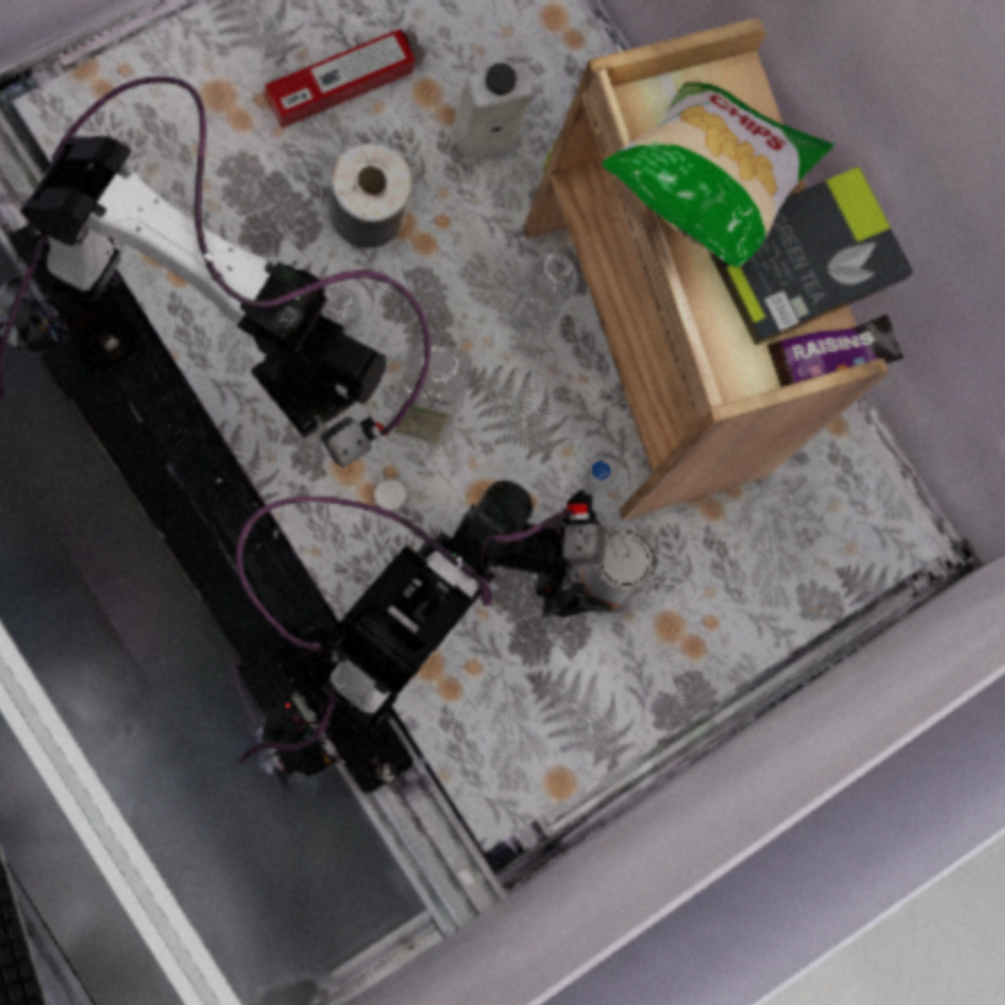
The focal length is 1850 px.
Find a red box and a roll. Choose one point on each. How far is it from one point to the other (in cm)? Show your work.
Red box: at (307, 100), depth: about 230.6 cm
Roll: at (364, 189), depth: about 230.7 cm
Gap across the image: about 13.1 cm
Depth gap = 230.7 - 230.6 = 0.1 cm
Total distance = sqrt(gap across the image^2 + depth gap^2) = sqrt(13.1^2 + 0.1^2) = 13.1 cm
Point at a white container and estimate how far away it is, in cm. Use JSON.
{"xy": [479, 119], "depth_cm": 224.9}
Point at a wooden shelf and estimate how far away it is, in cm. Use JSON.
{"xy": [740, 434], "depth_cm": 197.1}
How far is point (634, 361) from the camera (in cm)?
212.7
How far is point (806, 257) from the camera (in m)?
1.92
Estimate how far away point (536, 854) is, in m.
2.27
